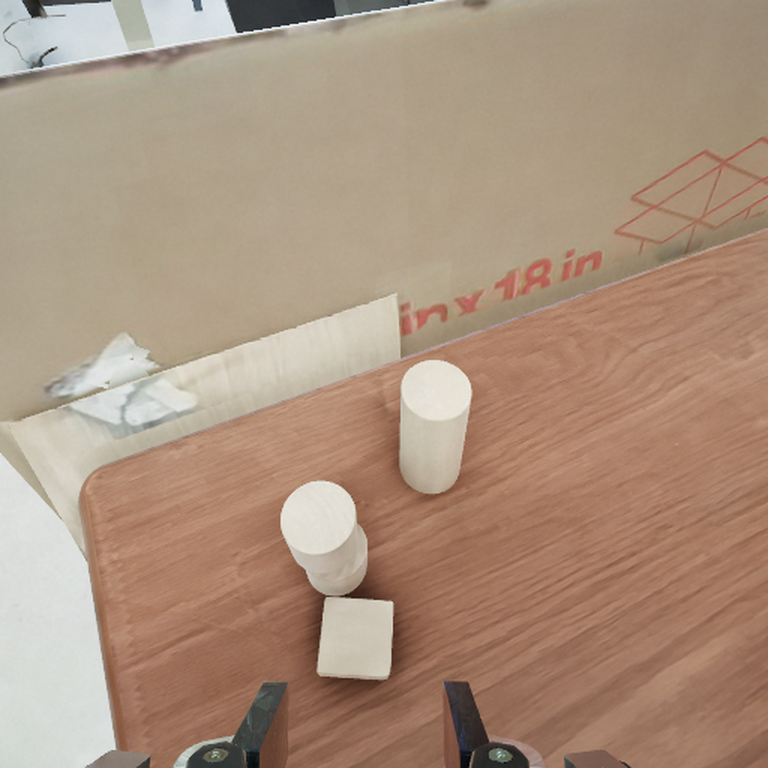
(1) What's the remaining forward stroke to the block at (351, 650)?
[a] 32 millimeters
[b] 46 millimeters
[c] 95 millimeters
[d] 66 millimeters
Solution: [d]
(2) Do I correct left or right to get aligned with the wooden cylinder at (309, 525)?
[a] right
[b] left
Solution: [b]
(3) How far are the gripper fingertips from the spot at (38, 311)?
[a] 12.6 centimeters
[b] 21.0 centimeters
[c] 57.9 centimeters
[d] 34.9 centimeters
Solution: [b]
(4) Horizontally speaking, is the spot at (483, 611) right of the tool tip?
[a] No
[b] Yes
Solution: [b]
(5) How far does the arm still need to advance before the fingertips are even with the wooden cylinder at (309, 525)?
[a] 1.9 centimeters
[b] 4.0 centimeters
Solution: [b]
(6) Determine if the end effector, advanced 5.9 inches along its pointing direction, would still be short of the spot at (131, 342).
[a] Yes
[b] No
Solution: [b]
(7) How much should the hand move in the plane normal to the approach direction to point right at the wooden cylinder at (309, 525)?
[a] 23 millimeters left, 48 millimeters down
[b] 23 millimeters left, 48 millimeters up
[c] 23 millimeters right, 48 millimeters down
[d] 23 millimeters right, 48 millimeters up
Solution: [b]
